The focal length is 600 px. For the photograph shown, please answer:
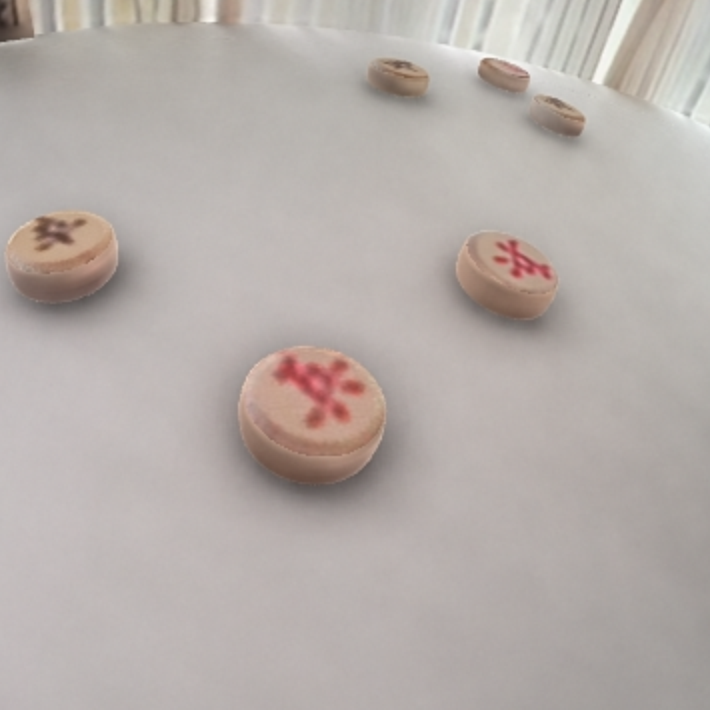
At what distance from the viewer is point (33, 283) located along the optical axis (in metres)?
0.12

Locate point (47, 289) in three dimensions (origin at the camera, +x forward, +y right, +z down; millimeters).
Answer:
(118, -65, -17)

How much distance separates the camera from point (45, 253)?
12.0 cm

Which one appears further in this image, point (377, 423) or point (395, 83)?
point (395, 83)

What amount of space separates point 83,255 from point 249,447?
59 mm

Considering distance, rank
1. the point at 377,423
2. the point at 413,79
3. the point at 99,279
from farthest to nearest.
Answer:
the point at 413,79
the point at 99,279
the point at 377,423

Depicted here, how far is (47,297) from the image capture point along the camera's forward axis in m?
0.12

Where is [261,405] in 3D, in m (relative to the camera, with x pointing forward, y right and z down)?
(0.101, -0.016, 0.009)

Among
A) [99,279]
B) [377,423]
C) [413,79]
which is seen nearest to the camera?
[377,423]

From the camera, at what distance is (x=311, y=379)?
4.24 inches

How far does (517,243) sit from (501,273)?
17 mm

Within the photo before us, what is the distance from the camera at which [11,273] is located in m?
0.12

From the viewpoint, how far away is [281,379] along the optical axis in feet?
0.35

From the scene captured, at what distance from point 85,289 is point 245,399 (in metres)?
0.05

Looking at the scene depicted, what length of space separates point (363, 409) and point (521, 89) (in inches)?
9.67

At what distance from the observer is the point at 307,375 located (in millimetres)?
108

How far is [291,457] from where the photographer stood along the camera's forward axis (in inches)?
3.83

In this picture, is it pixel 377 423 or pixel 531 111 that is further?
pixel 531 111

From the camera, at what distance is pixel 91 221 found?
130 millimetres

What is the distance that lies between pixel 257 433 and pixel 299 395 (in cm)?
1.1

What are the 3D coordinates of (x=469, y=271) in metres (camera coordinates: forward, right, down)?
(0.148, 0.029, -0.021)

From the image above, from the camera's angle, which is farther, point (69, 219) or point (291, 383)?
point (69, 219)
